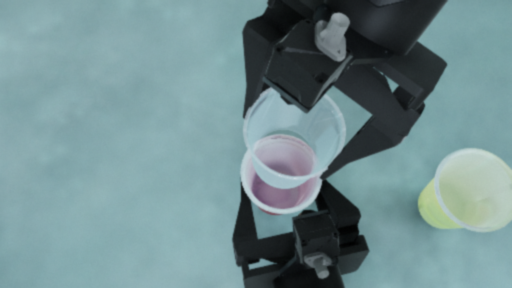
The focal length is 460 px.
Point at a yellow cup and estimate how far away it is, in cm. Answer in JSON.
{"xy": [485, 206], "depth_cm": 44.1}
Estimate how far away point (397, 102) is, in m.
0.247
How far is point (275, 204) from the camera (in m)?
0.474
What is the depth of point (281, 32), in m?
0.281
